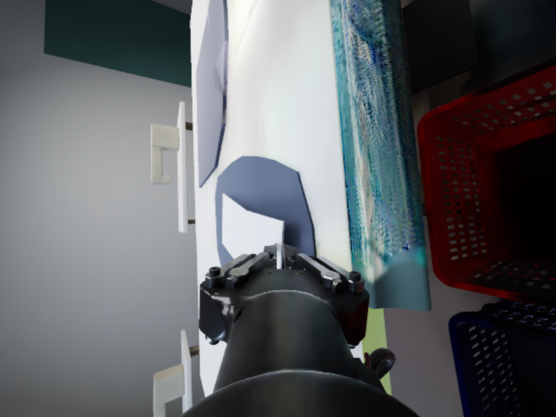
Q: what depth is the surface at x=325, y=265 at
A: Maybe 14 centimeters.
Q: From the camera, how far is the surface at x=240, y=269?
A: Roughly 12 centimeters from the viewpoint.
Q: i need the depth for the surface at x=549, y=233
A: About 53 centimeters.
Q: Which is closest to the camera between the surface at x=317, y=316 and the surface at x=251, y=295?
A: Looks like the surface at x=317, y=316.
Q: how far away is the surface at x=240, y=328 from the camera in this shot
A: Its depth is about 8 centimeters.
Q: How far off is the surface at x=227, y=68 from whoever took this picture?
A: Roughly 46 centimeters.
